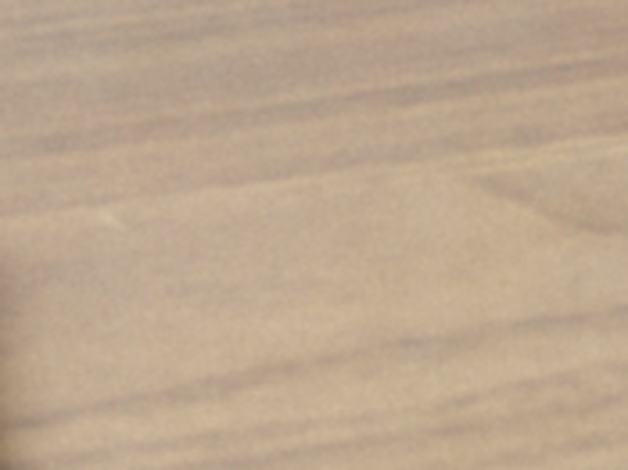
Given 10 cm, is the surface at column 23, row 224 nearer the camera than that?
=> No
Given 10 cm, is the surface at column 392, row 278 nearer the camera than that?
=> No
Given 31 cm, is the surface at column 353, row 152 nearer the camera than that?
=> Yes
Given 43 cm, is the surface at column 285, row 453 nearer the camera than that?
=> Yes
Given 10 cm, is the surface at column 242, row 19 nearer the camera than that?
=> No
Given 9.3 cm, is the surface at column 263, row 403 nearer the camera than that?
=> No
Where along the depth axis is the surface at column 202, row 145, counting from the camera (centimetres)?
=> 22.0 cm
